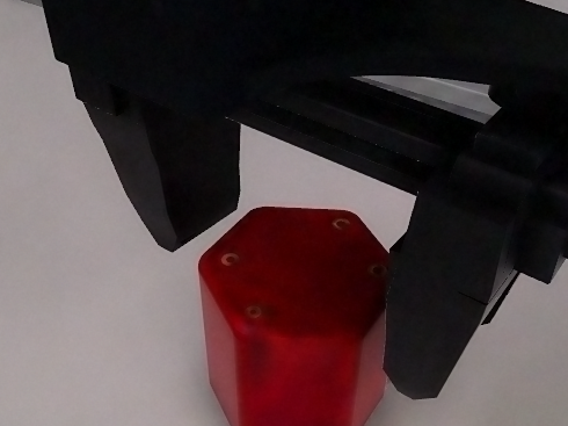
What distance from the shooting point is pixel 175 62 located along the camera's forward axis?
0.244ft

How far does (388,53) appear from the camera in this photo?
0.08 metres

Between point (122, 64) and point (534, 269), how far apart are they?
6.0 cm

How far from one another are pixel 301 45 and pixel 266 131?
0.04 m

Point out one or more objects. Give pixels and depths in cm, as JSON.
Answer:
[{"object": "red hexagonal block", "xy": [310, 382], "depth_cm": 13.7}]

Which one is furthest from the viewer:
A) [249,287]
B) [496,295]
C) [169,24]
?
[249,287]

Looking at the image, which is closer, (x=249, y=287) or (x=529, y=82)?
(x=529, y=82)

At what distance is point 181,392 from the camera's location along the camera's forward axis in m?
0.17

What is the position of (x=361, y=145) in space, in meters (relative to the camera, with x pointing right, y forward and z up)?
(0.012, 0.111, 0.011)

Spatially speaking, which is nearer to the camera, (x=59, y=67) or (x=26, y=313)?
(x=26, y=313)

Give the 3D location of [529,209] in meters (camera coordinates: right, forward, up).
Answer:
(0.032, 0.091, 0.000)

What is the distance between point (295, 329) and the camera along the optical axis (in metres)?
0.13

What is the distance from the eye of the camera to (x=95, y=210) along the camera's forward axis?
220 mm

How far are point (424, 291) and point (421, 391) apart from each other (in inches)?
1.07

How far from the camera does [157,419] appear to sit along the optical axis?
0.16 meters

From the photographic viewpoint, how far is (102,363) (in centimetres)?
17.5

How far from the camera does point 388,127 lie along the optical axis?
0.10 m

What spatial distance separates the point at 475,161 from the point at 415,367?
41mm
